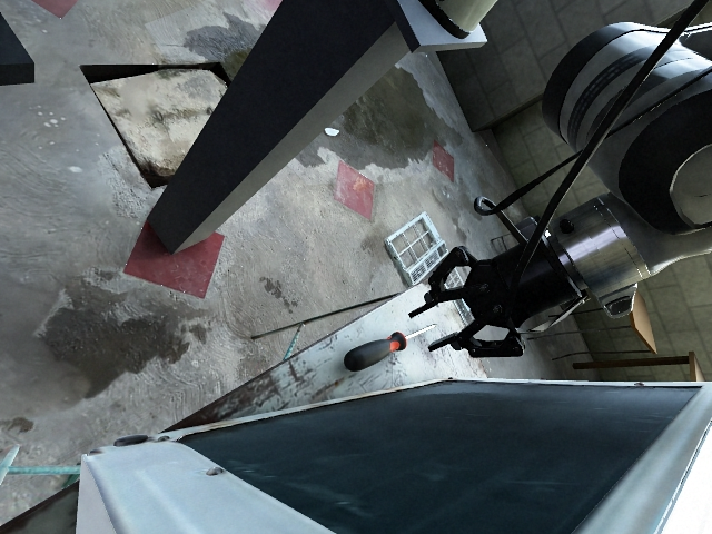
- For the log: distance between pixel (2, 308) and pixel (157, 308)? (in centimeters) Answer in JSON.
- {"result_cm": 32.4}
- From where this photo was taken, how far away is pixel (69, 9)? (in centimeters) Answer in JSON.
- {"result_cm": 109.2}
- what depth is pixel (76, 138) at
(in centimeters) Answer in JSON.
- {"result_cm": 102.0}
